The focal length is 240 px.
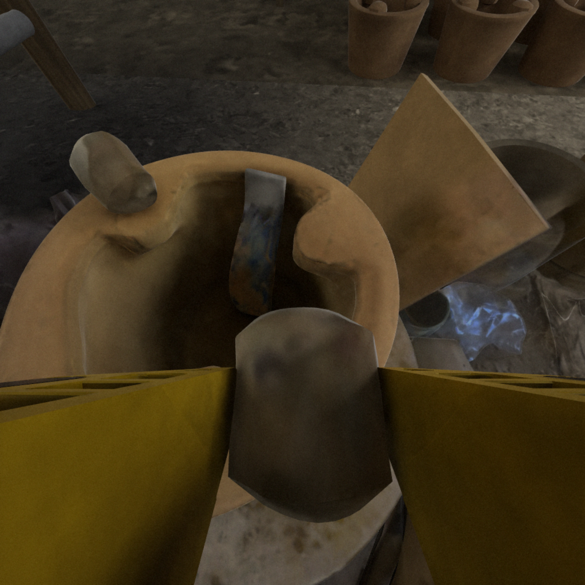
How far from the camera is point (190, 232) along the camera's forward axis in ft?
0.921

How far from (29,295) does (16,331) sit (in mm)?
27

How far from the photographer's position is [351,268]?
0.181m

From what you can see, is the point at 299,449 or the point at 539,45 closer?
the point at 299,449

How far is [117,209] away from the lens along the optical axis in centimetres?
18.0

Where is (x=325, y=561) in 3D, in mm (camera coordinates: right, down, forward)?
(34, 275, 245)

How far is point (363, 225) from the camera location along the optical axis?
192mm

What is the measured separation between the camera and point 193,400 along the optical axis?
42mm

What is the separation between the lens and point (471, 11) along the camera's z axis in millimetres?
779

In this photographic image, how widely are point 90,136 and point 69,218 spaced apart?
0.073 metres

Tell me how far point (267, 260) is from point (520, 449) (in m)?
0.258

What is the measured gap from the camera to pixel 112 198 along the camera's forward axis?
0.556ft

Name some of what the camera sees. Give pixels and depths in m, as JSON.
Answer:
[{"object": "clear plastic bag", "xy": [505, 333], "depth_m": 0.451}]

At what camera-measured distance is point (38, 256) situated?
180mm

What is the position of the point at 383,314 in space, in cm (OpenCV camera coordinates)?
(5.8, 1.4, 15.3)

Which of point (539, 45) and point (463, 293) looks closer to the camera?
point (463, 293)

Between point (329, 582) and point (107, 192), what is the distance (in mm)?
553

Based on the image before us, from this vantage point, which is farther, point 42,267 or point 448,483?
point 42,267
